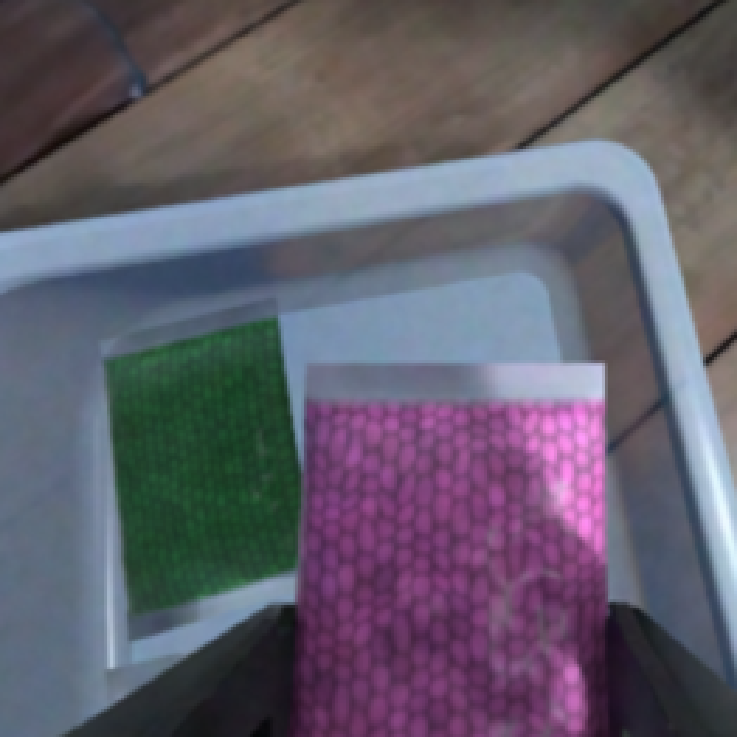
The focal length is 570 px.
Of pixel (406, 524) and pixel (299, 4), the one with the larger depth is pixel (299, 4).
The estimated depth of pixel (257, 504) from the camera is 0.163 m.
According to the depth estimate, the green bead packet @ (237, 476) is 0.163 m from the camera.
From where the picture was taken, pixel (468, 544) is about 0.085 m away.
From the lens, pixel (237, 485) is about 0.163 m away.
